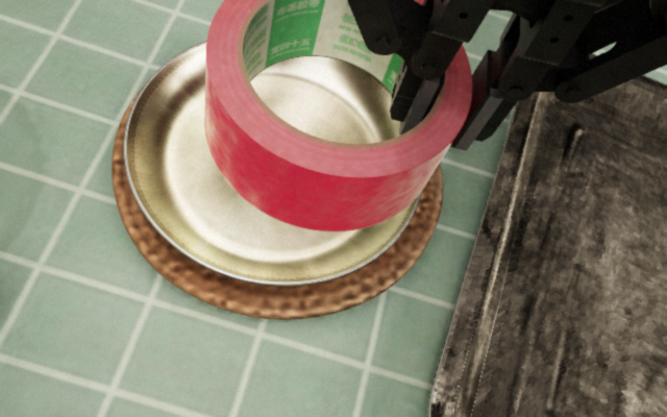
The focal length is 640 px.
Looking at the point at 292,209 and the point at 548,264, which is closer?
the point at 292,209

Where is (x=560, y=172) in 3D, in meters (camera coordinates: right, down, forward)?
(0.120, -0.019, 0.340)

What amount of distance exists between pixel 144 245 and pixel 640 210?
25.1 centimetres

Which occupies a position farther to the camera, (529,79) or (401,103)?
(401,103)

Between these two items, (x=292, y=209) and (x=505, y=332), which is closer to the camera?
(x=292, y=209)

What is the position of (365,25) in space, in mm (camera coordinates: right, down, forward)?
(10, -59, 208)

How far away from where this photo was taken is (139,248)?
275mm

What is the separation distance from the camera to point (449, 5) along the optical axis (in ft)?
0.621

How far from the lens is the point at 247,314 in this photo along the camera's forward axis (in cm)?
27.0

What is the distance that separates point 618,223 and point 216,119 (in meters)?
0.217

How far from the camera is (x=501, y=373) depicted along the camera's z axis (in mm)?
281

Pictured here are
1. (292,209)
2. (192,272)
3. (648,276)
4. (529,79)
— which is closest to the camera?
(529,79)

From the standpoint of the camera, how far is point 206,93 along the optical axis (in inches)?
9.40

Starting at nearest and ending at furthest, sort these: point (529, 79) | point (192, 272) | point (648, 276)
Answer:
point (529, 79), point (192, 272), point (648, 276)

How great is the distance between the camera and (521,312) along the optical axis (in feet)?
0.975

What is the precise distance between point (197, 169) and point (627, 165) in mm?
230

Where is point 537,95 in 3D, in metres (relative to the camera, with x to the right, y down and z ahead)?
(0.108, -0.060, 0.341)

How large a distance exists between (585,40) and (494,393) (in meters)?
0.149

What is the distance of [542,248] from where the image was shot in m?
0.316

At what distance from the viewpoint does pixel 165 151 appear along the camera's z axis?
0.971 feet

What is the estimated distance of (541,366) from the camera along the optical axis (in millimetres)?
286

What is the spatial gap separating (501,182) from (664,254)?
97 mm

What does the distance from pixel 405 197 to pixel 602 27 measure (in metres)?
0.091
